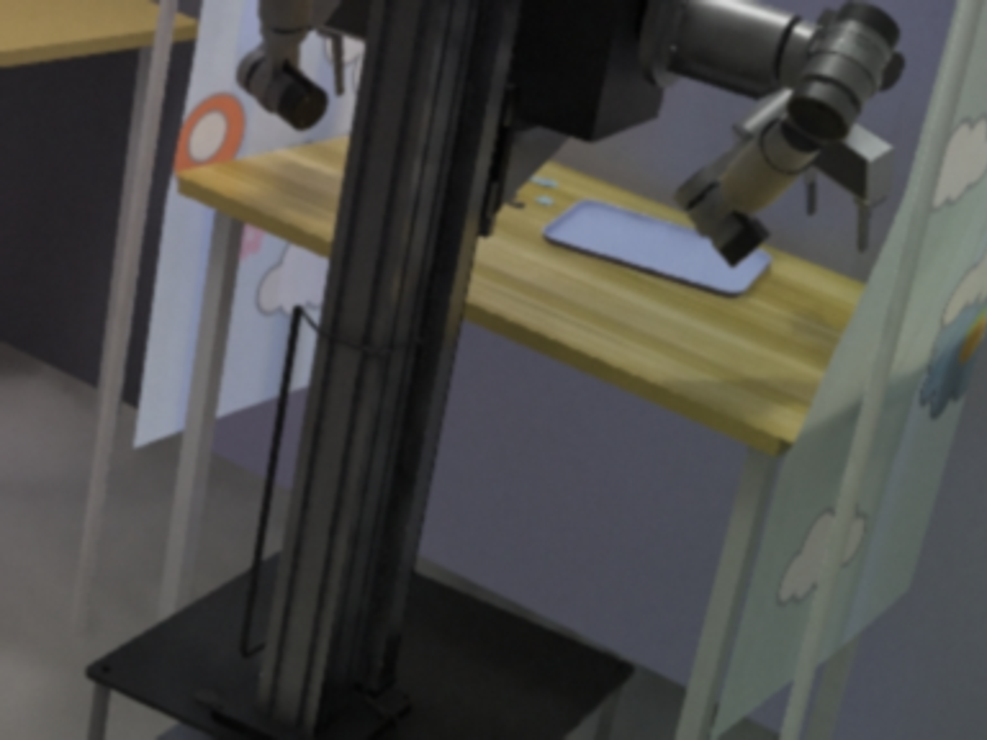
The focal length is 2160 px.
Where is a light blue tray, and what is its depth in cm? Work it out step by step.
Location: (636, 247)
Edges: (558, 217), (757, 278)
Size in pixels = √((757 - 558)² + (278 - 217)²) = 208 px
True size ≈ 29.7 cm
Depth = focal length × true size / size in pixels = 2160 × 29.7 / 208 = 308.4 cm
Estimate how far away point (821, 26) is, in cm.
230.6
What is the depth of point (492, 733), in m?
2.586
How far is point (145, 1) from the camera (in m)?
3.654
